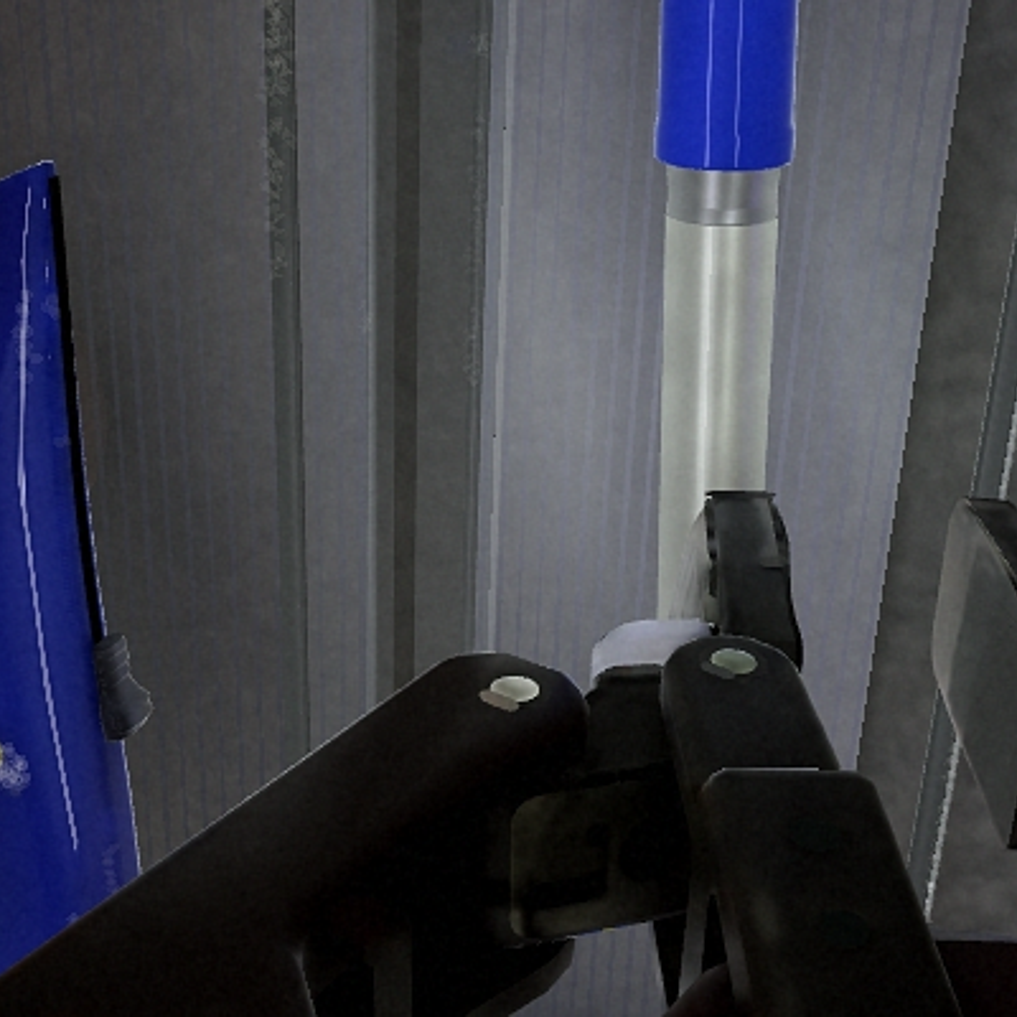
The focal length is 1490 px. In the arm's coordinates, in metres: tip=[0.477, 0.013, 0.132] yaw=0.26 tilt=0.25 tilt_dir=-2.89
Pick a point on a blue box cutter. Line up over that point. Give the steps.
Blue box cutter: at (8, 797)
Going straight down, the gripper lands at: (887, 453)
Offset right in the picture ~ -0.112 m
Offset up in the picture ~ -0.050 m
Picture right, in the arm's axes = (cos(yaw), sin(yaw)) = (cos(0.26), sin(0.26)) = (0.966, 0.257)
Picture up, in the arm's axes = (-sin(yaw), cos(yaw)) = (-0.257, 0.966)
Move = offset right * picture right + offset up * picture up = -0.112 * (0.966, 0.257) + (-0.050) * (-0.257, 0.966) = (-0.095, -0.077) m
New position = tip + move = (0.477, 0.013) + (-0.095, -0.077) = (0.382, -0.064) m
Length of the move = sqrt((-0.095)**2 + (-0.077)**2) = 0.122 m
Lined up before moving (within 0.02 m)? 0.122 >= 0.02, so no
